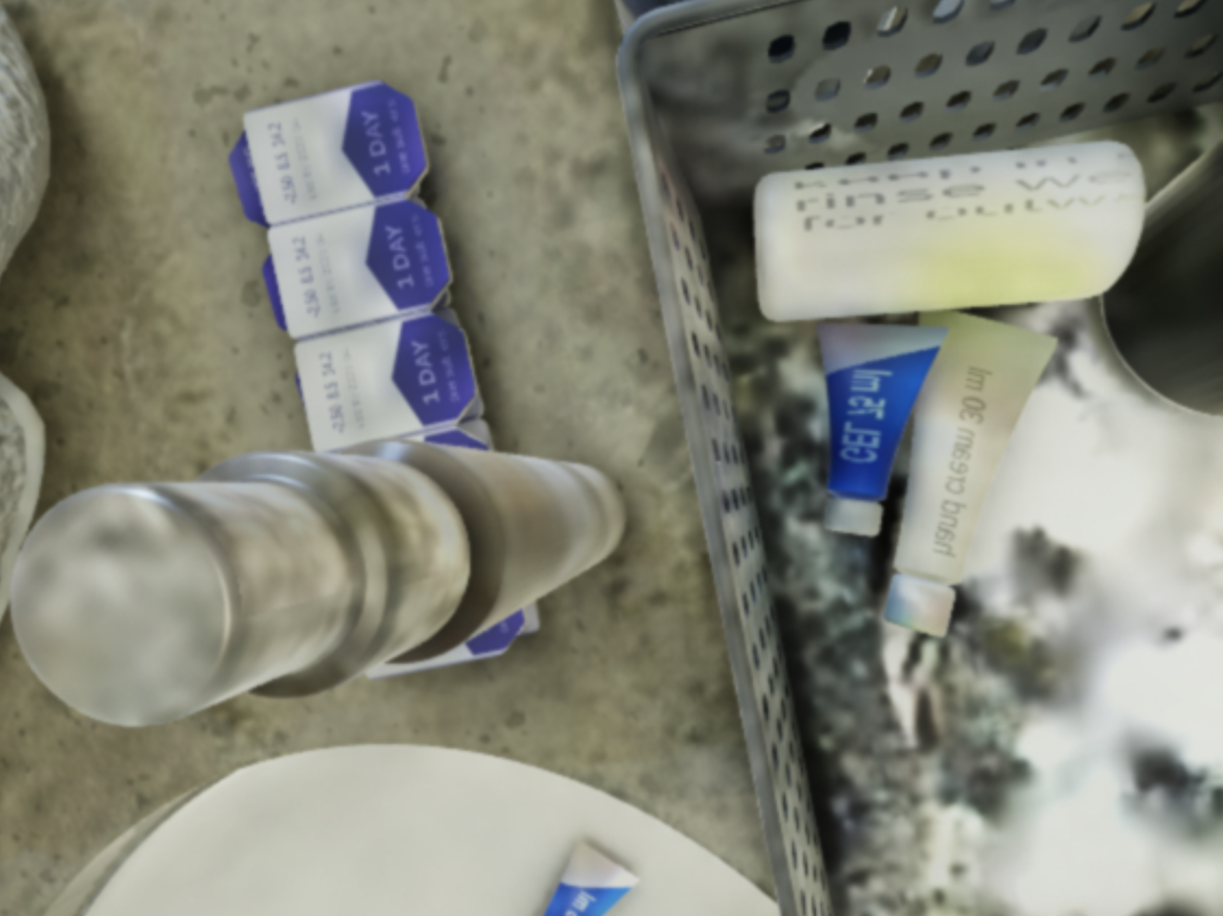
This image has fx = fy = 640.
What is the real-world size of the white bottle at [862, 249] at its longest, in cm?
~7.7 centimetres
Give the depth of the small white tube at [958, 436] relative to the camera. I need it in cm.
~15.1 centimetres
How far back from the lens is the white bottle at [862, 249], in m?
~0.133 metres
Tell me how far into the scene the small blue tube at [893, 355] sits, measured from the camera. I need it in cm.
~15.4 centimetres
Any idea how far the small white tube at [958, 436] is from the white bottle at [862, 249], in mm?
~49 millimetres
